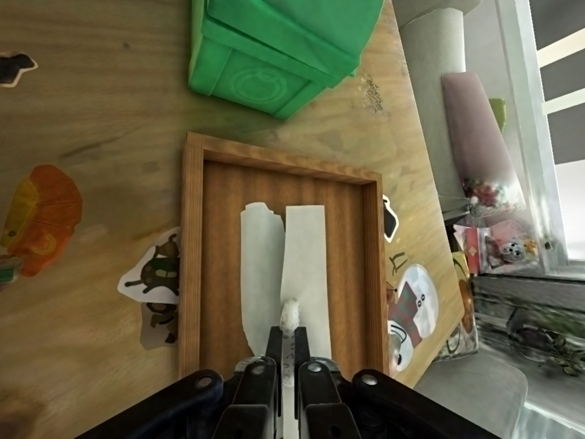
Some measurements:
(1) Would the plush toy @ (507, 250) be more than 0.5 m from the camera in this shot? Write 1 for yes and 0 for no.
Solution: 1
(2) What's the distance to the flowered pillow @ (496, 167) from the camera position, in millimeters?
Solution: Approximately 1006 mm.
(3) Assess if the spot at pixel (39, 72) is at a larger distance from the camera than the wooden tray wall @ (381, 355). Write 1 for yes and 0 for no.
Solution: 0
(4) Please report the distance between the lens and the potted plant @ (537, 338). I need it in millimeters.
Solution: Approximately 1174 mm.
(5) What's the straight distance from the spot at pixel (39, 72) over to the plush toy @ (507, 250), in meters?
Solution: Approximately 1.695 m.
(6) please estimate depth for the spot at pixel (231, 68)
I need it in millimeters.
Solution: Approximately 121 mm.
